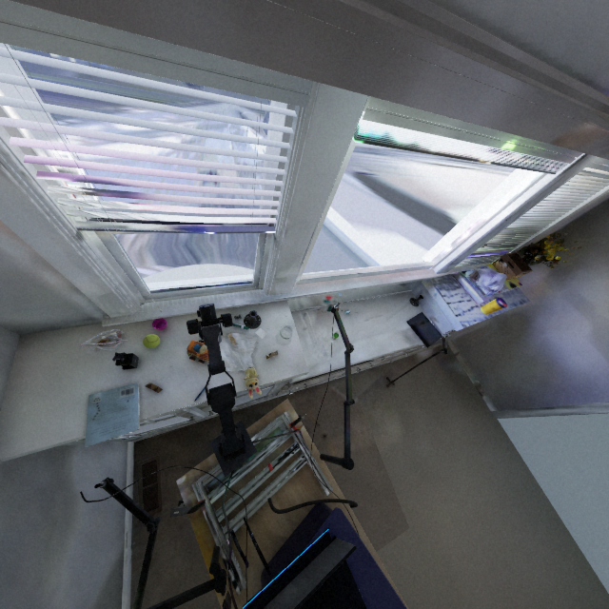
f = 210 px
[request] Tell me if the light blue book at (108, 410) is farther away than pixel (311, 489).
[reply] No
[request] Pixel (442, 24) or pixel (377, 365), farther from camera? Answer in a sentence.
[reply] Pixel (377, 365) lies farther out.
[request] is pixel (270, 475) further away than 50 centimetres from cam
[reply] Yes
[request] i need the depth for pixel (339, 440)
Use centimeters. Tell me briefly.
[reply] 197.0 centimetres, roughly.
